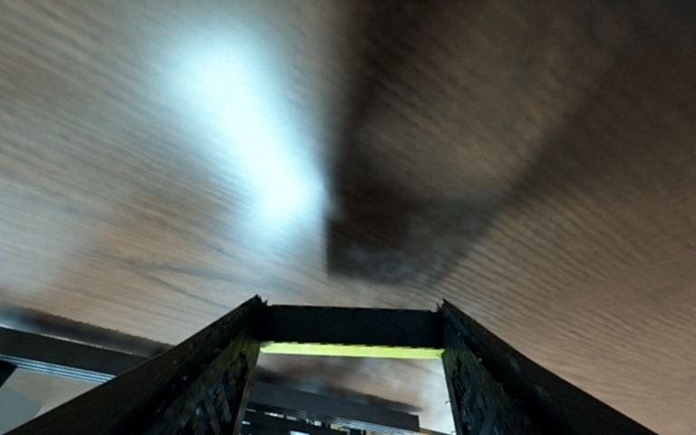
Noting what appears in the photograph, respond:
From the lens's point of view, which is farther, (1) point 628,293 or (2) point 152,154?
(1) point 628,293

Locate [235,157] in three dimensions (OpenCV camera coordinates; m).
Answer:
(-0.042, -0.022, 0.098)

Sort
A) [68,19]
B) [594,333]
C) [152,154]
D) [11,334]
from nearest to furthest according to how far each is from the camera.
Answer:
[68,19]
[152,154]
[594,333]
[11,334]

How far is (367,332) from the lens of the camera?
3.36 inches

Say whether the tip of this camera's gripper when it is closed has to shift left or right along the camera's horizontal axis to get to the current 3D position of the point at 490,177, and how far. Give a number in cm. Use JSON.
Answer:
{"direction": "right", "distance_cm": 5.0}

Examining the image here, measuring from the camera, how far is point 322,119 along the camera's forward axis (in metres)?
0.085

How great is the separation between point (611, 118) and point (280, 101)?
98 mm

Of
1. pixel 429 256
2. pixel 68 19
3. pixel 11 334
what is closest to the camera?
pixel 68 19

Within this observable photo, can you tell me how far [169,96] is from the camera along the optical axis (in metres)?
0.084

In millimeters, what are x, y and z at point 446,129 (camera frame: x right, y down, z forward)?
(31, -28, 84)

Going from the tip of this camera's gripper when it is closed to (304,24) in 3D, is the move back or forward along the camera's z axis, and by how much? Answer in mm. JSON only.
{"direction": "back", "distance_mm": 25}

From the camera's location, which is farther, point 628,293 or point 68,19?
point 628,293

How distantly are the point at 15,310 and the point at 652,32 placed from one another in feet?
1.368

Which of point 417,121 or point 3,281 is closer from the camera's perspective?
point 417,121

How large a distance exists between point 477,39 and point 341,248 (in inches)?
3.74

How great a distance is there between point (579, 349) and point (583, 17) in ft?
0.719

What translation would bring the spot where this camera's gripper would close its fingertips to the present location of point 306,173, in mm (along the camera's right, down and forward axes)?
(-17, -50, 8)

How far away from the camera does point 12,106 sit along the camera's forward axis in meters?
0.091

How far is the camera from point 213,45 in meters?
0.073

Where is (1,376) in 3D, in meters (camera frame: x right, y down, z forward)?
(-0.302, 0.139, 0.230)

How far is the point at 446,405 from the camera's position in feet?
1.116

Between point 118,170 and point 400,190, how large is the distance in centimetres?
11.4

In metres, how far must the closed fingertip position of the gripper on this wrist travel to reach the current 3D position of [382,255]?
0.045

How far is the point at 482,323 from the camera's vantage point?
0.173 meters

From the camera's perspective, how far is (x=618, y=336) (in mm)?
170

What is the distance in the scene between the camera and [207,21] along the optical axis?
69 millimetres

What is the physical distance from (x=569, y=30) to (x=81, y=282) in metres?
0.278
